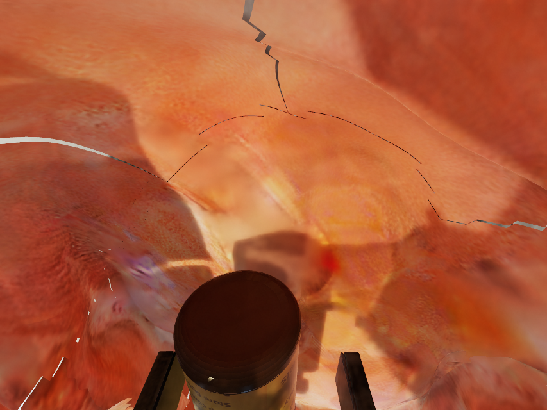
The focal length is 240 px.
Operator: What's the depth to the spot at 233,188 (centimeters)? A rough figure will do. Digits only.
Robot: 11
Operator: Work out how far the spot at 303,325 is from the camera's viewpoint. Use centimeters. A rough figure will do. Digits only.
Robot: 13
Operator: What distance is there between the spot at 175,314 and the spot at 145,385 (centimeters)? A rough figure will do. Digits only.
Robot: 8
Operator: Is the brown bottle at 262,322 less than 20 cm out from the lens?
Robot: yes
